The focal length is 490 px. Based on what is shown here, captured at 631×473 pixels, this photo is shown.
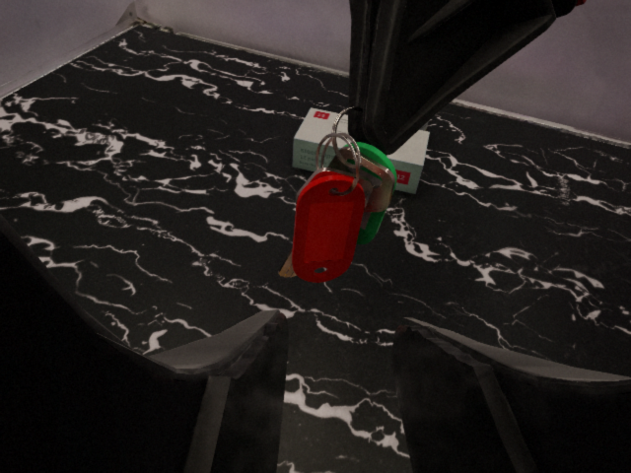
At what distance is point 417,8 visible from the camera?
0.15 metres

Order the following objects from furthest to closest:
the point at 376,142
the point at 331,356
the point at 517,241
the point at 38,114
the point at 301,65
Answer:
the point at 301,65, the point at 38,114, the point at 517,241, the point at 331,356, the point at 376,142

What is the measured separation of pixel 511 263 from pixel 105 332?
38.6 cm

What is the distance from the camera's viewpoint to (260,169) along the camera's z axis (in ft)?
1.43

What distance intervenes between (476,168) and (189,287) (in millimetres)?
291

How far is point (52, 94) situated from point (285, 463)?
445 millimetres

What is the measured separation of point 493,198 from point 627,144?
0.22 m

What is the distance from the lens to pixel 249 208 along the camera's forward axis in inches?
15.70

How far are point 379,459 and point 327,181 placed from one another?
18.3cm

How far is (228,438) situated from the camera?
0.05 meters

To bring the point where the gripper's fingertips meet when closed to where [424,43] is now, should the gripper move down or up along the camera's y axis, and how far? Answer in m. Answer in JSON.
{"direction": "up", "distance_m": 0.079}

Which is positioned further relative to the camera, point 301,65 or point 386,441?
point 301,65

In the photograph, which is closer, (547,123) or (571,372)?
(571,372)

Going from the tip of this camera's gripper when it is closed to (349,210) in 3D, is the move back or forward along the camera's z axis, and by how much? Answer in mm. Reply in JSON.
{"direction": "forward", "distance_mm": 38}

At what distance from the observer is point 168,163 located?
0.43 metres

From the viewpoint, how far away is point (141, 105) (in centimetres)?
50.0

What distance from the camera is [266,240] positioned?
373mm

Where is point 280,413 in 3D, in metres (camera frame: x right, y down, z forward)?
(-0.007, 0.038, 0.103)

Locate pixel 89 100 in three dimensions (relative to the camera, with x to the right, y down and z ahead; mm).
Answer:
(-233, -141, 500)

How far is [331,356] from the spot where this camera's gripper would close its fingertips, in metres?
0.20

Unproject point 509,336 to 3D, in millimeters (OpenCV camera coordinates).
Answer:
(130, 67, 326)

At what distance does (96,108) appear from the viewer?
489 millimetres

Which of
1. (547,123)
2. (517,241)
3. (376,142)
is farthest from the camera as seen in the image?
(547,123)

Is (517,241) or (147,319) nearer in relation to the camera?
(147,319)

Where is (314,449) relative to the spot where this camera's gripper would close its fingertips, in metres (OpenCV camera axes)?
(-0.007, 0.099, 0.147)

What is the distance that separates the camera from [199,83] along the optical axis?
0.54m

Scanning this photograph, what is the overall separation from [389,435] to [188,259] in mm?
183
